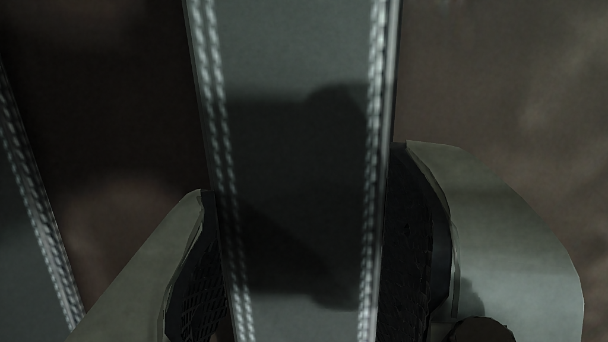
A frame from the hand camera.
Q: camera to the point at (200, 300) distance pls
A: Approximately 11.2 centimeters
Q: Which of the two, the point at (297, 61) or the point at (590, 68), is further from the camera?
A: The point at (590, 68)
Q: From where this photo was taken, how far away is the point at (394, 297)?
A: Approximately 11.5 centimeters
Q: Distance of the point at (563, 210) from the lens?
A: Approximately 17.6 centimeters
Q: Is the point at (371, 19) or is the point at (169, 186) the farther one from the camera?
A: The point at (169, 186)
